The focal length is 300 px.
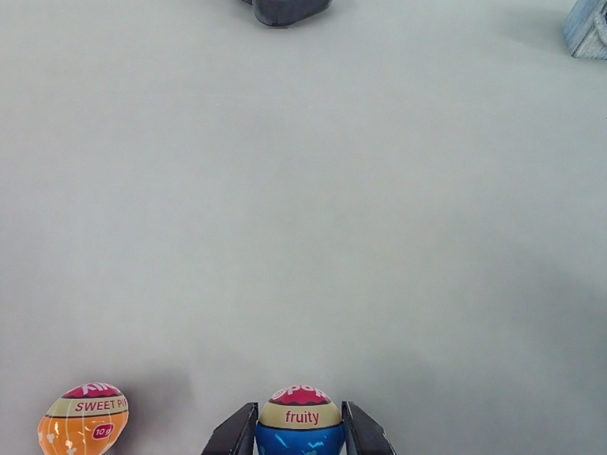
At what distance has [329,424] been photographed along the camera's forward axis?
0.08 metres

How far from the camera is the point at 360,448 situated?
0.228 ft

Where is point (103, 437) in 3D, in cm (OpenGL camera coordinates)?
(-6.8, -7.1, -10.3)

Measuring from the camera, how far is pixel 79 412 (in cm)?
10.2

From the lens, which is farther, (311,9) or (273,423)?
(311,9)

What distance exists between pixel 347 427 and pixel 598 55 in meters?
0.41

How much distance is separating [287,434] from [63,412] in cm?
7.9

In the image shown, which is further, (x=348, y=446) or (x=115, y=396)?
(x=115, y=396)

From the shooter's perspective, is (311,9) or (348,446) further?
(311,9)

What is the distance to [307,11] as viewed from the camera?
12.51 inches

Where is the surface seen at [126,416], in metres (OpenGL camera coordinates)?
(-0.066, -0.071, -0.114)

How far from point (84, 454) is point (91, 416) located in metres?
0.01

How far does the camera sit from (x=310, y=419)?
0.08 metres

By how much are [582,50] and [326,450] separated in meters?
0.41

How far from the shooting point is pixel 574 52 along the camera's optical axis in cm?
29.5

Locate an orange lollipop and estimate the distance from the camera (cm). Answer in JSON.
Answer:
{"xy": [92, 423], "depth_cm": 10.1}

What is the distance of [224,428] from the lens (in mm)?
80

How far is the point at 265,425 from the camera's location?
0.08m
